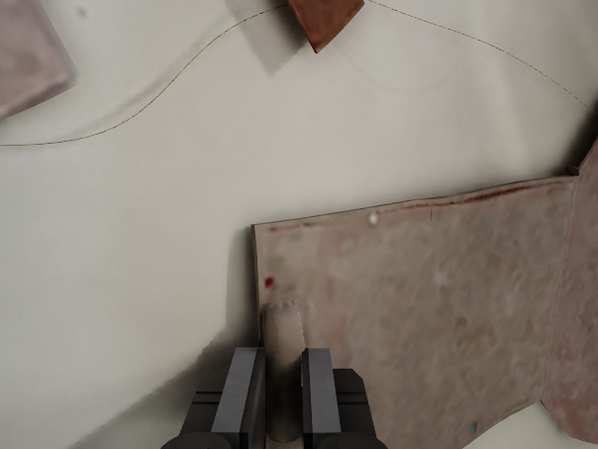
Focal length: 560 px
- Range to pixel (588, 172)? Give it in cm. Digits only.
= 19.2
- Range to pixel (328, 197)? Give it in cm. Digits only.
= 14.6
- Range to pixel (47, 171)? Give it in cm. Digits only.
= 10.9
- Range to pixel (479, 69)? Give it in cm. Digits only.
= 16.6
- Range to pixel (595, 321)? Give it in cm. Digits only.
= 22.1
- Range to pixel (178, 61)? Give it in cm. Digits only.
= 11.8
